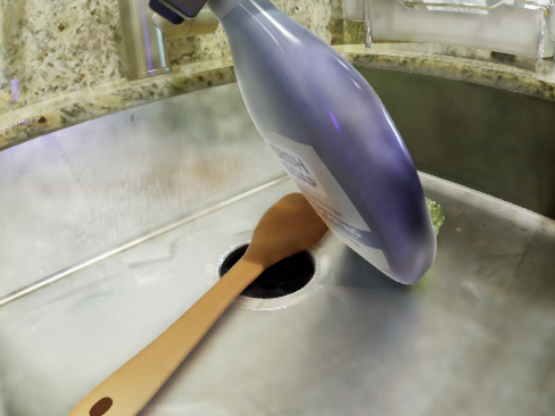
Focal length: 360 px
Input: Distance of the blue bottle near column 312, row 118 from the lens? Reply in plain English.
Output: Looks like 17.2cm.
Input: Pixel column 223, row 196 and the blue bottle near column 312, row 118: distance? Reply in plain English.
Output: Roughly 24.9cm.
Input: please estimate depth for the dish rack near column 494, row 31
Reply in plain English.
Output: I'd say 38.3cm.
Input: For pixel column 23, row 122 and the wooden spatula near column 131, row 388, whose distance to the camera is larger? Reply in plain English.
Output: Pixel column 23, row 122 lies farther out.
Input: Can you measure the dish rack near column 494, row 31 to the wooden spatula near column 131, row 388? Reply in plain English.
Output: My estimate is 55.8cm.
